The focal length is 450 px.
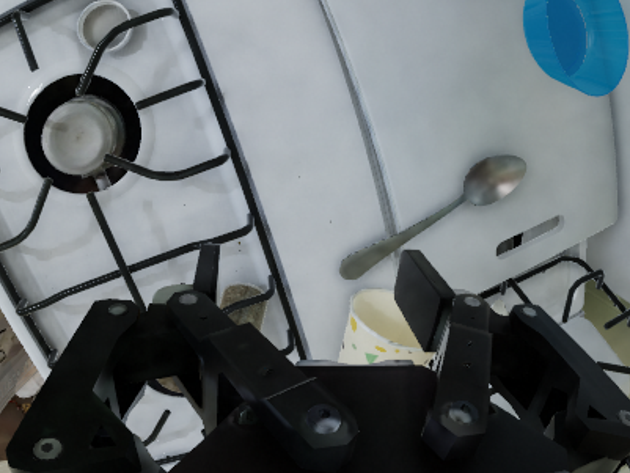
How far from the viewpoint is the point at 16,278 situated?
0.333m

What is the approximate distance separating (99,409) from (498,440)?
0.080m

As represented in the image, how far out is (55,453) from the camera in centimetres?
6.1

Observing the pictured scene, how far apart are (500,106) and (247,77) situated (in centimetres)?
22.4

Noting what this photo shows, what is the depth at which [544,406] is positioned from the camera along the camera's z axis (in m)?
0.112

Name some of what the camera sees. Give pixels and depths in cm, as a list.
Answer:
- black stove grate (201,65): 31.4 cm

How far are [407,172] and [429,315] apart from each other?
24.6 centimetres

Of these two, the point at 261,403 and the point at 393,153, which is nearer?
the point at 261,403

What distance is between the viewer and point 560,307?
19.65 inches

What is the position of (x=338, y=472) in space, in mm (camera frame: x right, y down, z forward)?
(6, 41, 72)

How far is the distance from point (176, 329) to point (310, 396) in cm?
4.7

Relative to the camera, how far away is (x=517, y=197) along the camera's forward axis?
41.1cm

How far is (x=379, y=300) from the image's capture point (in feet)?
1.364

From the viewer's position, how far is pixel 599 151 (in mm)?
424

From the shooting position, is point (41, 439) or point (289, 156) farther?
point (289, 156)

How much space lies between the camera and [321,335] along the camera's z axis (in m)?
0.415

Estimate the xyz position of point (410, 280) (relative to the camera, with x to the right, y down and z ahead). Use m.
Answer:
(0.035, 0.015, 0.160)
